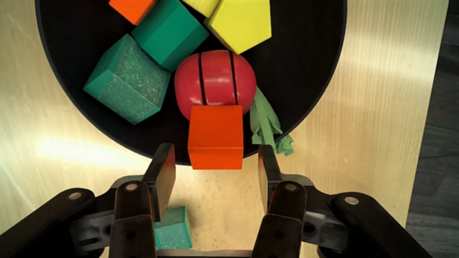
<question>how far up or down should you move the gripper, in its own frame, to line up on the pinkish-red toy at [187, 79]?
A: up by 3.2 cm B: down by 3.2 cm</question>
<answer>A</answer>
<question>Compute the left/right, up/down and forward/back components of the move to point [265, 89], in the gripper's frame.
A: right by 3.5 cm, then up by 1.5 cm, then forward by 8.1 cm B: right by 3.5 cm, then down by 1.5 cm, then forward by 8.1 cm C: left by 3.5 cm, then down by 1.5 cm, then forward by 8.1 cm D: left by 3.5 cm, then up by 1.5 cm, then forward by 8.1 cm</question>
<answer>A</answer>
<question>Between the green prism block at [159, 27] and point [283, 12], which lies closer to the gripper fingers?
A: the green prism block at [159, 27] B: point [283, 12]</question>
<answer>A</answer>
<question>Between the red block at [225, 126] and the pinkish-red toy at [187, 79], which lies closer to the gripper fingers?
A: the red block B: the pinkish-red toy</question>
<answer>A</answer>
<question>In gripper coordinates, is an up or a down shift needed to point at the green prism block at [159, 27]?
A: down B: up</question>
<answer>B</answer>
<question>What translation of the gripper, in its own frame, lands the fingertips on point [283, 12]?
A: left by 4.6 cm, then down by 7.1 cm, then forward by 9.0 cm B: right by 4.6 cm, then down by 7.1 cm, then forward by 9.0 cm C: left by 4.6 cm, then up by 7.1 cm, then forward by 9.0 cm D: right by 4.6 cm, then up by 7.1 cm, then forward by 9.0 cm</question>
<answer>D</answer>
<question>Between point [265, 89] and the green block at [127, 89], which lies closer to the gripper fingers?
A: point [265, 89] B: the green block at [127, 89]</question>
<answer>B</answer>
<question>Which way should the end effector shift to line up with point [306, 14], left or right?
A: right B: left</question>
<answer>A</answer>
